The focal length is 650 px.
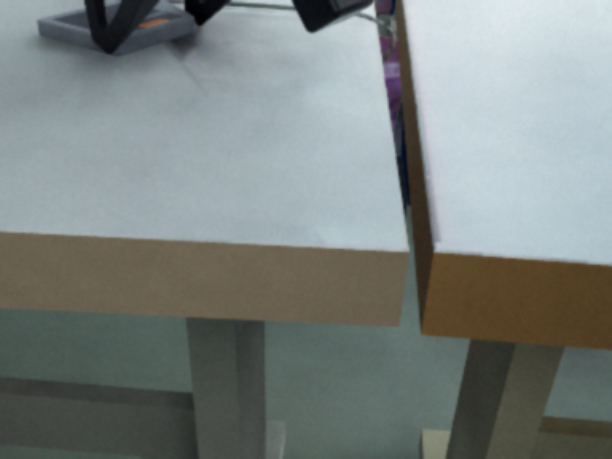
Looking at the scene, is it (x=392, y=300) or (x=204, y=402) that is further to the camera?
(x=204, y=402)

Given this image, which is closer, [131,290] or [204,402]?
[131,290]

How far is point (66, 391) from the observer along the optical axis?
765mm

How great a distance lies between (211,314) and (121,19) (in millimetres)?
194

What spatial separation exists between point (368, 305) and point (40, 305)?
0.119 m

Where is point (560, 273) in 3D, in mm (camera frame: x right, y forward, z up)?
(88, 220, -15)

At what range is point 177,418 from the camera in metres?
0.754

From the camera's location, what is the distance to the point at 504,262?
0.721 feet

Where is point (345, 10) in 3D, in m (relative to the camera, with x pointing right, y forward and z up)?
(0.019, 0.317, 0.107)

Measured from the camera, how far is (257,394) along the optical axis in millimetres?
710

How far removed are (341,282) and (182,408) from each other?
0.571m

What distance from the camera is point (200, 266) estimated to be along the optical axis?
0.226m

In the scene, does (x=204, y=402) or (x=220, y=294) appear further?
(x=204, y=402)

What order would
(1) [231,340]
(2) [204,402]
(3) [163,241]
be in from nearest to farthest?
(3) [163,241]
(1) [231,340]
(2) [204,402]

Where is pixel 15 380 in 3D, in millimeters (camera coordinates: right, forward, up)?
(-341, 778, -177)

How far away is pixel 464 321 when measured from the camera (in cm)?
23.5

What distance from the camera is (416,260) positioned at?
0.898 ft

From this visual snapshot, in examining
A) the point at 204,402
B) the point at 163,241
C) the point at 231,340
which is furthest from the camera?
the point at 204,402

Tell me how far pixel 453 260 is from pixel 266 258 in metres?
0.064

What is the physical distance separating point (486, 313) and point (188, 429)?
603mm

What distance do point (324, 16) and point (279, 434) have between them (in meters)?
0.844

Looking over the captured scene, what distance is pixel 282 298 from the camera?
23.2 cm

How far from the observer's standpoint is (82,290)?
23.5cm
